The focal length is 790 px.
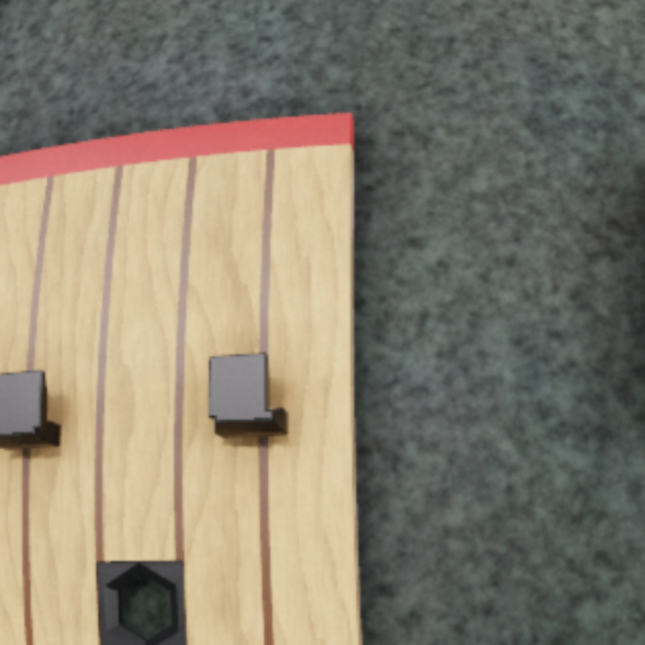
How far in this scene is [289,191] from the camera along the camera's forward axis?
0.142 metres

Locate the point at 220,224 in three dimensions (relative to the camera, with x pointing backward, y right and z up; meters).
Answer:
(-0.142, -0.019, 0.018)

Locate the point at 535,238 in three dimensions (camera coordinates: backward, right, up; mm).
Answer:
(-140, 38, 16)

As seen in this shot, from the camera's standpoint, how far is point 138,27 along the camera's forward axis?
6.63 inches

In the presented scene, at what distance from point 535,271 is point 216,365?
0.058 metres

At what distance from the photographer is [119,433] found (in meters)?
0.133

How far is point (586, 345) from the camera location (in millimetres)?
133

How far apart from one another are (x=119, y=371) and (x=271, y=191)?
4.1cm

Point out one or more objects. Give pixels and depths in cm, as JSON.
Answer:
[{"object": "table", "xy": [232, 422], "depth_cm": 12.3}]

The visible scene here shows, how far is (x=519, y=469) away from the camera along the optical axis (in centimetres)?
12.8

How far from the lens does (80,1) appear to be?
0.174m

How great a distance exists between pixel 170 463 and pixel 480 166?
7.8 cm

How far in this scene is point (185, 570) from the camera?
0.125 metres

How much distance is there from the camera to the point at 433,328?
13.7 cm
